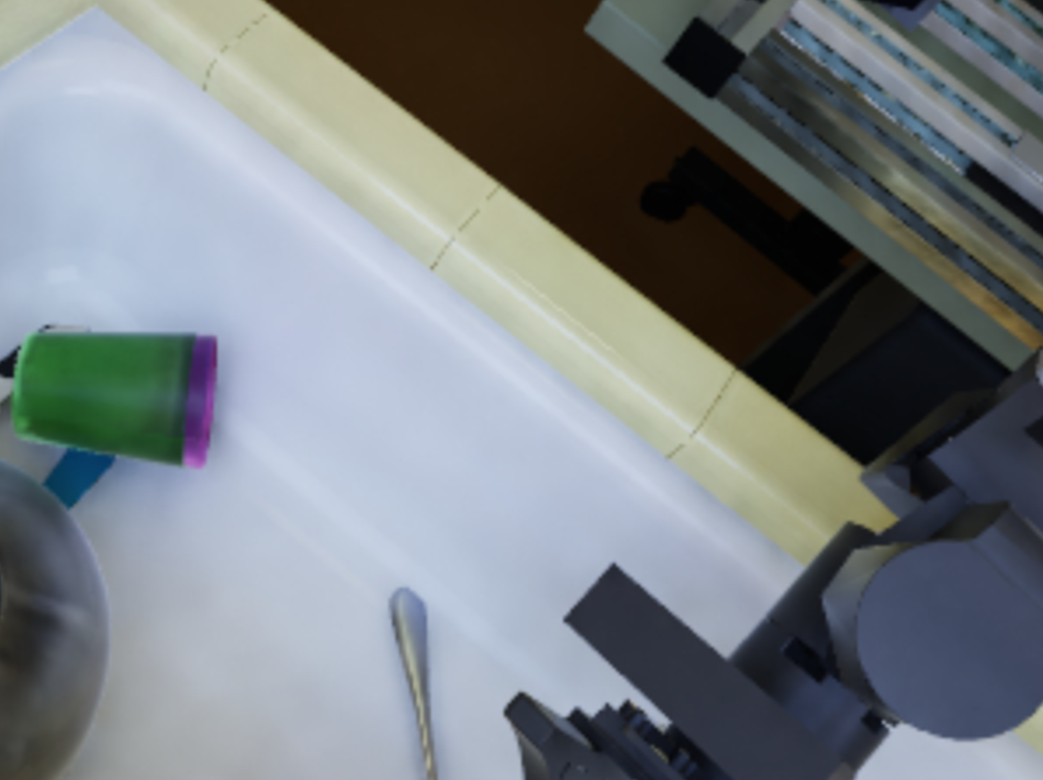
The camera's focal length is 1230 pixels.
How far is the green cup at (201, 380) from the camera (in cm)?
64.6
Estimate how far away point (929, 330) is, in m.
0.784
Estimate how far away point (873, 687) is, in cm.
35.8
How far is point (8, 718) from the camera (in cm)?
49.8
